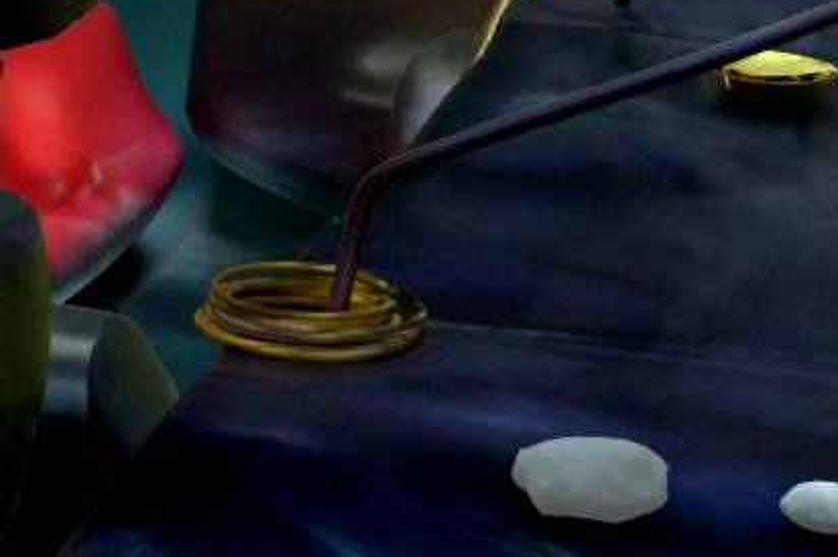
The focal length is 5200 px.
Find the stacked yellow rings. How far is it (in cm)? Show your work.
Pixel: (320, 330)
Endpoints: (195, 323), (418, 328)
Size in pixels = sqrt((418 - 195)**2 + (328 - 323)**2) = 223 px
True size ~ 4.8 cm
Depth = focal length * true size / size in pixels = 5200 * 4.8 / 223 = 111.9 cm
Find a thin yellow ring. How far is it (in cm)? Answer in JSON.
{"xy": [281, 267], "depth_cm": 114.6}
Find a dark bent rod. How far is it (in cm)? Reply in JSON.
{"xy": [399, 169], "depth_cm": 111.7}
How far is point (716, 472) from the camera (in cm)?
104.6
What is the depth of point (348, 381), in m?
1.089
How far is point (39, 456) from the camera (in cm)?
134.1
